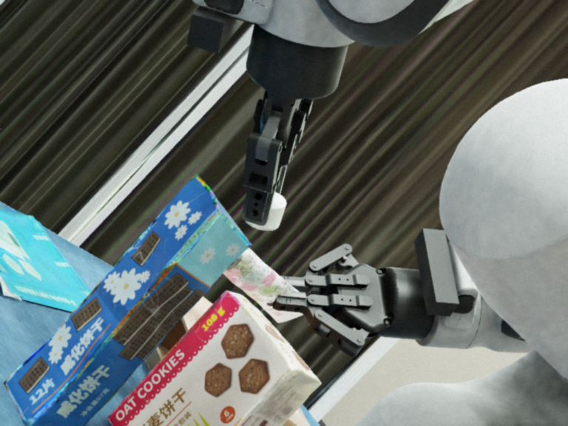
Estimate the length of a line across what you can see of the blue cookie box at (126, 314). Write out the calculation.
Physical span: about 6.3 cm
Opposite edges: (96, 286), (159, 344)
Apparent span = sqrt((159 - 96)^2 + (344 - 286)^2) = 86 px
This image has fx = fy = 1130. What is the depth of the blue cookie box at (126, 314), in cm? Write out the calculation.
Depth = focal length * physical span / apparent span = 1130 * 6.3 / 86 = 82.8 cm
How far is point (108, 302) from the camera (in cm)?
80.6
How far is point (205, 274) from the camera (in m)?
0.806
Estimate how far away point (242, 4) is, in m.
0.840
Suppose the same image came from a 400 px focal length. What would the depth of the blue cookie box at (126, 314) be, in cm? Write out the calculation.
Depth = focal length * physical span / apparent span = 400 * 6.3 / 86 = 29.3 cm
